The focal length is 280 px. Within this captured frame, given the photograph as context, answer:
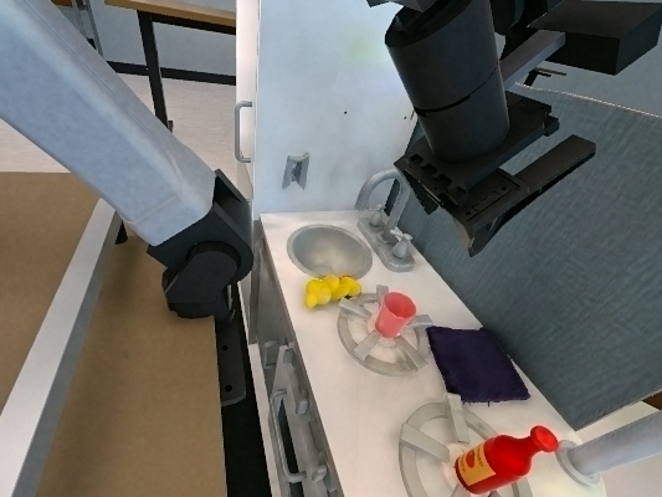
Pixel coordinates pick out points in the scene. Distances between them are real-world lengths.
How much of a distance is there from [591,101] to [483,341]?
0.32 m

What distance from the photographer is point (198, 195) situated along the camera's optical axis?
18.4 centimetres

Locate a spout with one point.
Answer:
[360, 201]

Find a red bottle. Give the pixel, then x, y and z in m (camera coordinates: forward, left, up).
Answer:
(502, 450), at (0.243, -0.138, -0.165)

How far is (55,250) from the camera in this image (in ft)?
0.92

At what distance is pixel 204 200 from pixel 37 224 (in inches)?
10.92

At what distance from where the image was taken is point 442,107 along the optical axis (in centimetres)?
19.9

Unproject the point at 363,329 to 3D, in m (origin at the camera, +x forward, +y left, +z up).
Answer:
(0.406, -0.043, -0.115)

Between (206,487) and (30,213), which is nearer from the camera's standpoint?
(206,487)

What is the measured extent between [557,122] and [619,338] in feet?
0.84

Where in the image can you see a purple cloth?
(463, 364)

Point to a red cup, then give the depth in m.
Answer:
(389, 323), 0.367 m

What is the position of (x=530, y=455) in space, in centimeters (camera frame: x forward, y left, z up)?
(23.1, -15.2, -15.9)

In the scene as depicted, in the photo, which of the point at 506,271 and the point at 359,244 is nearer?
the point at 506,271

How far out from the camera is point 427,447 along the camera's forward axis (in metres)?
0.29

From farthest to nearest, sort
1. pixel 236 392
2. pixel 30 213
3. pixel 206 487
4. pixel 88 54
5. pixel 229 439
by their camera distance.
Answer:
pixel 229 439
pixel 30 213
pixel 236 392
pixel 206 487
pixel 88 54

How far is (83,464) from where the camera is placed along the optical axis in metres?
0.17

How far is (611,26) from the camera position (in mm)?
185

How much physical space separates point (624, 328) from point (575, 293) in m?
0.05

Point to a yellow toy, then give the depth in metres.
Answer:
(350, 287), 0.438 metres

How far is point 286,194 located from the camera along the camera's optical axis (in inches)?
22.32

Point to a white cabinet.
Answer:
(251, 18)

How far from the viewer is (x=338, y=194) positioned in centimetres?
61.5
